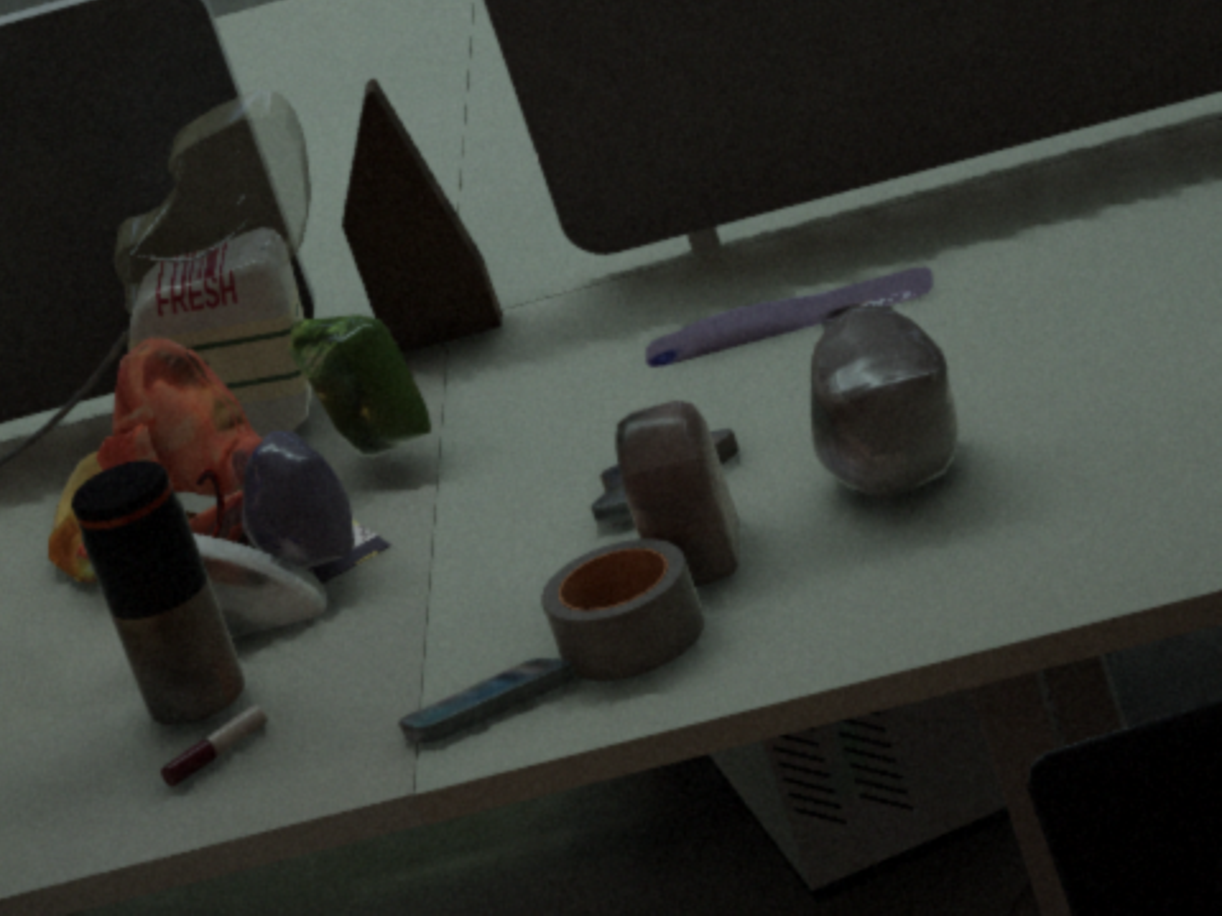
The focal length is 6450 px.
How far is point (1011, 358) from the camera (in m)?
4.59
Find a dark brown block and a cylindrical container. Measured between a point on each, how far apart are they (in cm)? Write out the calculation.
Dark brown block: at (440, 261), depth ≈ 487.2 cm
Cylindrical container: at (177, 595), depth ≈ 445.0 cm
Offset in the image plane ≈ 29.7 cm
Depth offset = 487.2 − 445.0 = 42.2 cm
Distance = √(offset in the image plane² + depth offset²) = √(29.7² + 42.2²) = 51.6 cm
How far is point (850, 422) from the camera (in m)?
4.41
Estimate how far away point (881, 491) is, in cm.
446.1
